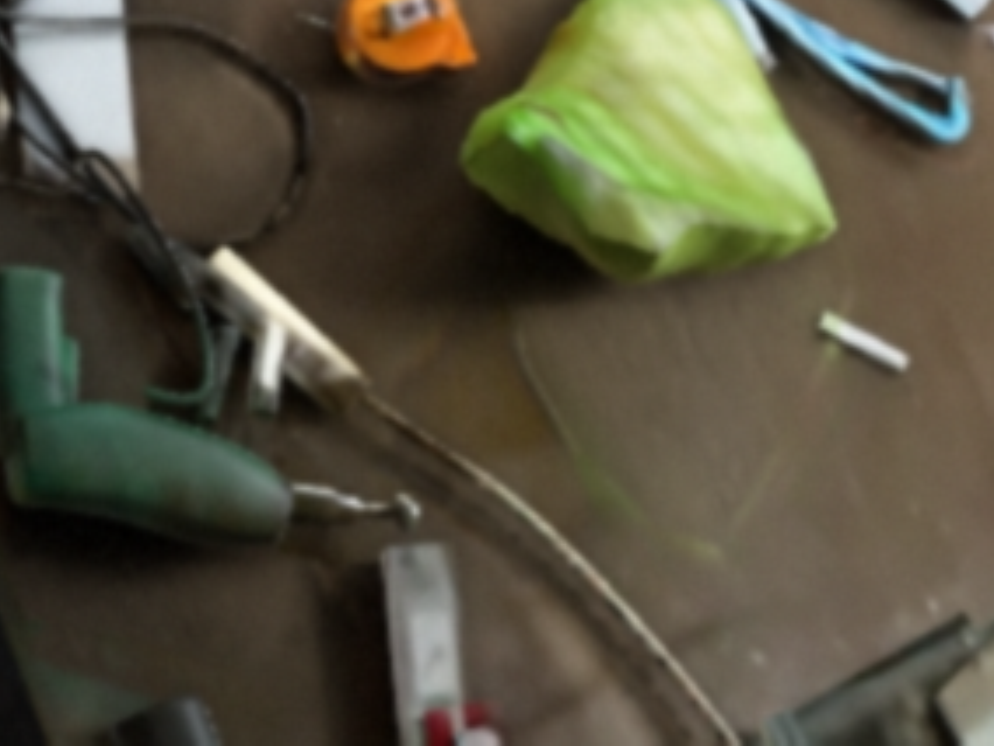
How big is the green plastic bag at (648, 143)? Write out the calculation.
Physical size ~ 20.3 cm
Edge pixels: (548, 42), (767, 262)
Size in pixels = sqrt((767 - 548)**2 + (262 - 42)**2) = 310 px
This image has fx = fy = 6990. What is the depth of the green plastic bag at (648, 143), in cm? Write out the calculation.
Depth = focal length * physical size / size in pixels = 6990 * 20.3 / 310 = 457.7 cm
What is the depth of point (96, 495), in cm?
432.9
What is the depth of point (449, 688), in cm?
438.0
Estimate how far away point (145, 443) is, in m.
4.337
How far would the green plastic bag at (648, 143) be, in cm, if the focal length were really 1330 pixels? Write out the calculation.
Depth = focal length * physical size / size in pixels = 1330 * 20.3 / 310 = 87.1 cm
